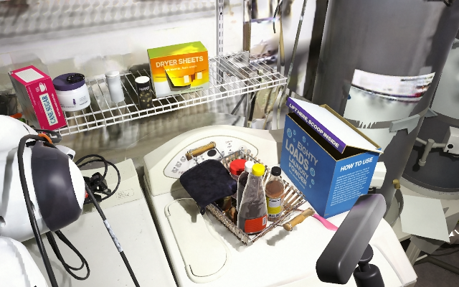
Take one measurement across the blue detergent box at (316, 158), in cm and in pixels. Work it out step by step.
True span ≈ 28.6 cm
Opposite edges: (295, 187), (347, 120)
Apparent span = √((347 - 295)² + (187 - 120)²) = 85 px
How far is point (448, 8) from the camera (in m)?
1.177
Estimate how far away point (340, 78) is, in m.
1.412
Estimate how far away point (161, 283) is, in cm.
98.0
